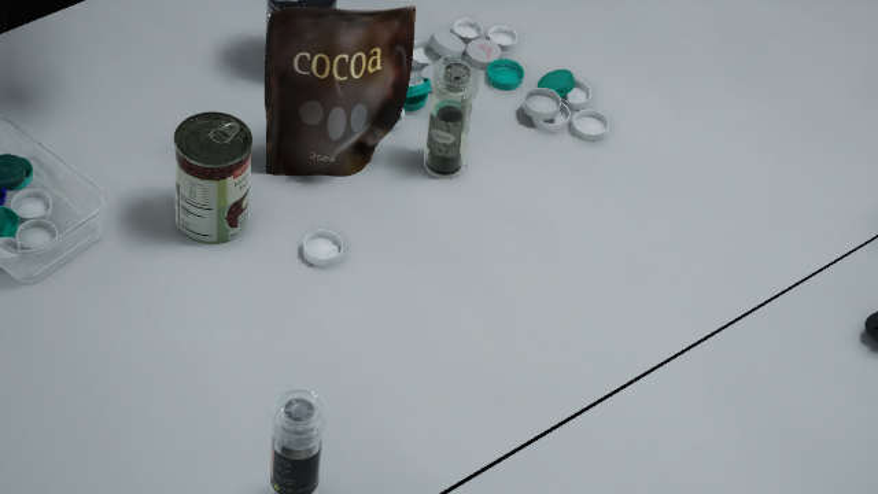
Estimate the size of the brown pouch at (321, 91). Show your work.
Physical size ≈ 14.4 cm
Edges: (265, 91), (407, 91)
Size in pixels = 407 - 265 = 142 px
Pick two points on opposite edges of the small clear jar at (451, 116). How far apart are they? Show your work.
Physical size ≈ 4.1 cm
Edges: (429, 113), (470, 119)
Size in pixels = √((470 - 429)² + (119 - 113)²) = 41 px
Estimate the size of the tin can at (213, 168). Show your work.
Physical size ≈ 13.0 cm
Edges: (213, 111), (213, 243)
Size in pixels = 243 - 111 = 132 px
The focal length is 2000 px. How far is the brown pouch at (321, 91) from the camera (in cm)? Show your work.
Distance = focal length · physical size / size in pixels = 2000 · 14.4 / 142 = 202.8 cm
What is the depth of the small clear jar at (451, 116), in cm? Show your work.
Distance = focal length · physical size / size in pixels = 2000 · 4.1 / 41 = 200.0 cm
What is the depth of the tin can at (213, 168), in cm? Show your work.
Distance = focal length · physical size / size in pixels = 2000 · 13.0 / 132 = 197.0 cm
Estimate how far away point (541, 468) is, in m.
1.819
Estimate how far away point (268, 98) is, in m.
1.973
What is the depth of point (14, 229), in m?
1.944
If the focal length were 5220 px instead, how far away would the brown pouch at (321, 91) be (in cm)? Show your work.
Distance = focal length · physical size / size in pixels = 5220 · 14.4 / 142 = 529.4 cm
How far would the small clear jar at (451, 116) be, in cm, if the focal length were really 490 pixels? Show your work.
Distance = focal length · physical size / size in pixels = 490 · 4.1 / 41 = 49.0 cm
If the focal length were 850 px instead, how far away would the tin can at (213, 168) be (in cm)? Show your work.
Distance = focal length · physical size / size in pixels = 850 · 13.0 / 132 = 83.7 cm
